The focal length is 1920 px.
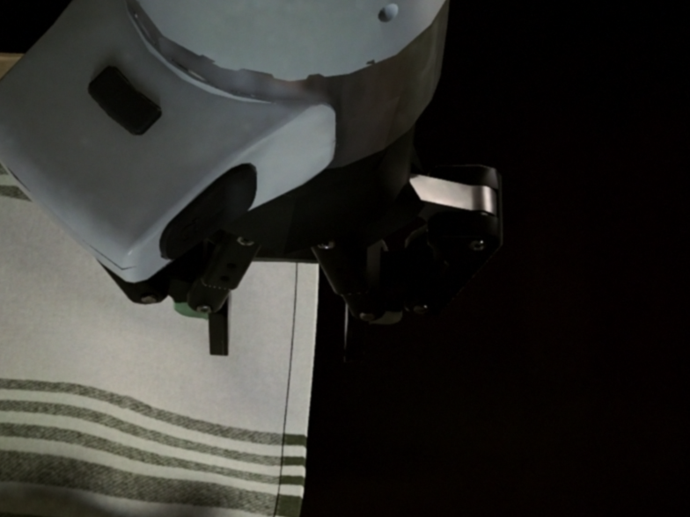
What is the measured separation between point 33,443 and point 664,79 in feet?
4.363

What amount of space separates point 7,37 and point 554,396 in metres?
0.592

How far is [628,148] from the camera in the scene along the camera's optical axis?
1.900m

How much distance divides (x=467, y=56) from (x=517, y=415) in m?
0.400

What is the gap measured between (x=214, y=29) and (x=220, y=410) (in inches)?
11.45

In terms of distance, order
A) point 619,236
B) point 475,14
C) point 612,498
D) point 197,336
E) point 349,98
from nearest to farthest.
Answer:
1. point 349,98
2. point 197,336
3. point 612,498
4. point 619,236
5. point 475,14

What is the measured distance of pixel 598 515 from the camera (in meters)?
1.710

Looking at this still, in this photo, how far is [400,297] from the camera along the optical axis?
655 mm

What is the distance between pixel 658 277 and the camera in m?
1.830

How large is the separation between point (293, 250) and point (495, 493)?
1178mm

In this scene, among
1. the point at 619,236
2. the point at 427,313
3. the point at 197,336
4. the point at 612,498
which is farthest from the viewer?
the point at 619,236

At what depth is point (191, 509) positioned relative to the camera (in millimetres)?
697

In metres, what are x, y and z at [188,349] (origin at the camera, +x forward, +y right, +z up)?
(0.754, -0.061, -0.036)

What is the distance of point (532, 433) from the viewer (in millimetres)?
1748

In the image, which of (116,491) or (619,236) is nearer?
(116,491)

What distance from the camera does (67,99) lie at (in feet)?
1.634

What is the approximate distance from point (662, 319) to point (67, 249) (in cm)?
111.5

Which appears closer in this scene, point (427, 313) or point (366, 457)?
point (427, 313)

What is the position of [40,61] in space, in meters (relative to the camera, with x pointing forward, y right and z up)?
(0.503, -0.080, 0.051)

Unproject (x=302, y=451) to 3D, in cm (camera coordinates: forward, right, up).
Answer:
(72.7, -1.6, -7.3)

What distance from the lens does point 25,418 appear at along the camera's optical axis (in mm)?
717

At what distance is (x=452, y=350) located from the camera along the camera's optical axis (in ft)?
5.863

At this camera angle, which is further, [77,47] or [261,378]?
[261,378]
